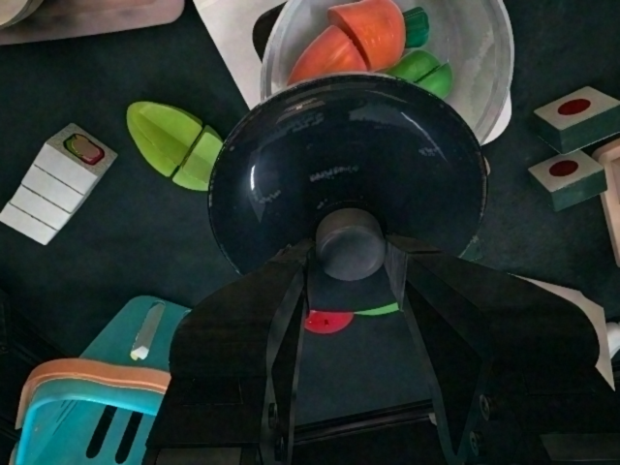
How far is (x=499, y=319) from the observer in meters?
0.071

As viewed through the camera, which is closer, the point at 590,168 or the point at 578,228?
the point at 590,168

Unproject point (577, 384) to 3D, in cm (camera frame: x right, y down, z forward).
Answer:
(4.8, 2.7, 6.6)

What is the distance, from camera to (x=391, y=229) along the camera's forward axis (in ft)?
0.486

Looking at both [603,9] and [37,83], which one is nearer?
[603,9]

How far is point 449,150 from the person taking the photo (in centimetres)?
13.1

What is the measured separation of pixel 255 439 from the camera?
0.061 m

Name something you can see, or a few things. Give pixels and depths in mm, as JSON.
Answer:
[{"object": "white block", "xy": [84, 161], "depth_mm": 260}, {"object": "green sushi slice", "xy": [563, 117], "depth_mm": 248}]

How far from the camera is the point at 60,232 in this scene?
1.099 feet

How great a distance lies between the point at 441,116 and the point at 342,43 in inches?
3.19

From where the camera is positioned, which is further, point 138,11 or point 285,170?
point 138,11

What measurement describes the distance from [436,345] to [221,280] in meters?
0.292

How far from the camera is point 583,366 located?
7.0 centimetres

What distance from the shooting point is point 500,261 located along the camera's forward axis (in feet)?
1.178

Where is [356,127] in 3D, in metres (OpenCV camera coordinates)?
(0.015, -0.035, 0.124)

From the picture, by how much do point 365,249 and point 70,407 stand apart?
0.413 meters

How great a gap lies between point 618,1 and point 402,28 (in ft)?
0.529

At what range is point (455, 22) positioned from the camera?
0.200 metres
